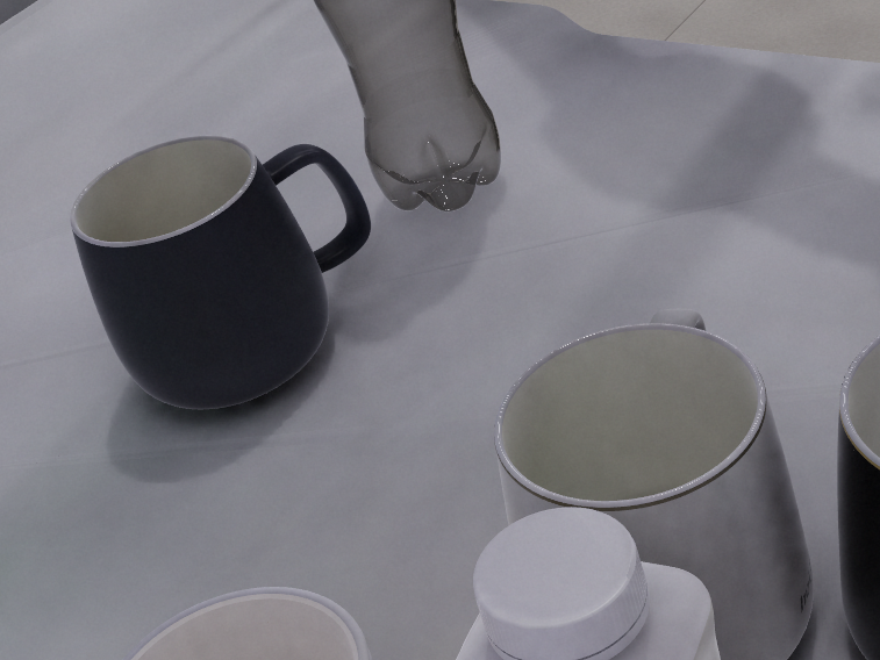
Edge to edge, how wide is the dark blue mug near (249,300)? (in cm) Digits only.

12.8

